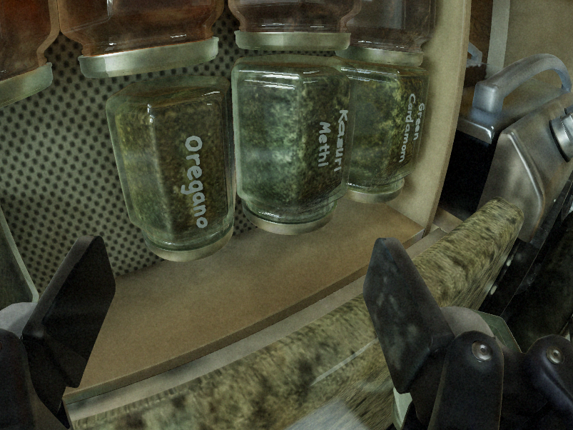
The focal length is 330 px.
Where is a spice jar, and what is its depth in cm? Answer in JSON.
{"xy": [168, 146], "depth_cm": 13.6}
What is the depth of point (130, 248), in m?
0.217
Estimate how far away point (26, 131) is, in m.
0.150
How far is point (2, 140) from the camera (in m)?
0.145
